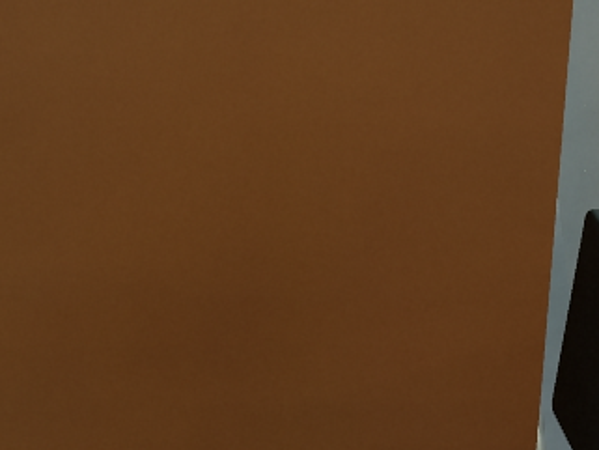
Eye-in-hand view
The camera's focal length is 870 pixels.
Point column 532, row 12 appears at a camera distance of 5.7 centimetres.
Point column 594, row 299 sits 7.6 centimetres from the camera.
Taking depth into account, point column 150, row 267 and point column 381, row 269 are 1.6 centimetres apart.
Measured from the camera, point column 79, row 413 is 6.4 centimetres away.
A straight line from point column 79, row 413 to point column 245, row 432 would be 1.2 centimetres long.
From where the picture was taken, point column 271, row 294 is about 6.2 centimetres away.
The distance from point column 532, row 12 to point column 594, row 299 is 2.9 centimetres.
